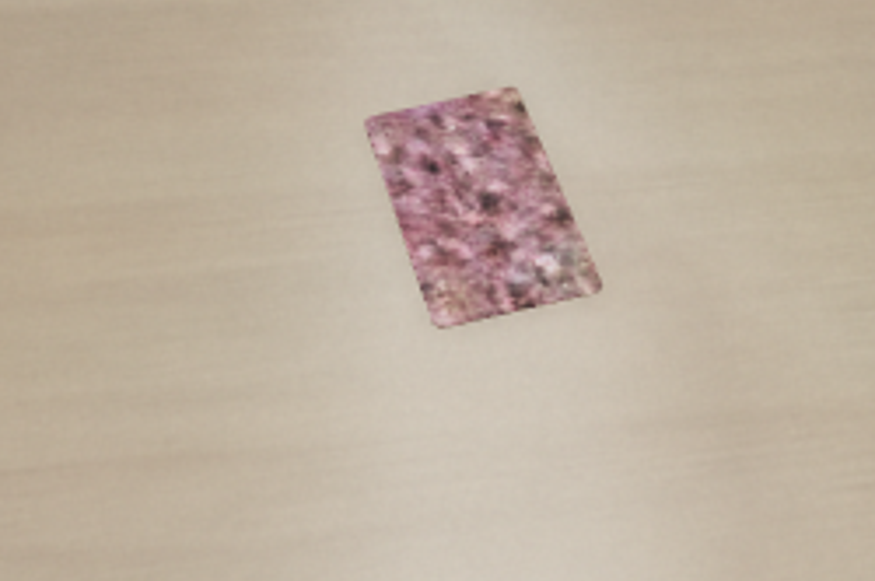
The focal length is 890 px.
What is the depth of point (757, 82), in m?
0.31
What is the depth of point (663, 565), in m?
0.24
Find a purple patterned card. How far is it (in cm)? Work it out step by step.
Position in the image: (519, 253)
Edges: (403, 232), (556, 179)
Size in pixels = sqrt((556 - 403)^2 + (232 - 179)^2) = 162 px
Physical size ≈ 5.4 cm
Depth = focal length * physical size / size in pixels = 890 * 5.4 / 162 = 29.7 cm
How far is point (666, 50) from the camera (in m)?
0.32
